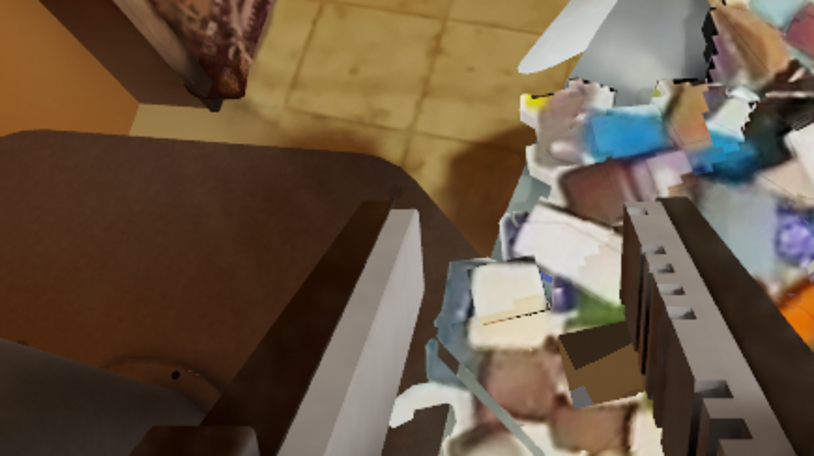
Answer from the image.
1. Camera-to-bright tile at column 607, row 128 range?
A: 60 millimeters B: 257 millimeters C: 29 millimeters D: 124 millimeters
D
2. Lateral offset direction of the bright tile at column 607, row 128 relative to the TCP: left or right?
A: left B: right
B
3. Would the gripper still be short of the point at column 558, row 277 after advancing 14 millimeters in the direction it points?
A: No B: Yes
B
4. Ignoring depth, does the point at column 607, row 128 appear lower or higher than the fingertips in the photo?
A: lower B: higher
B
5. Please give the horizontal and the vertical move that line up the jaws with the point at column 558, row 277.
6 millimeters right; 18 millimeters down
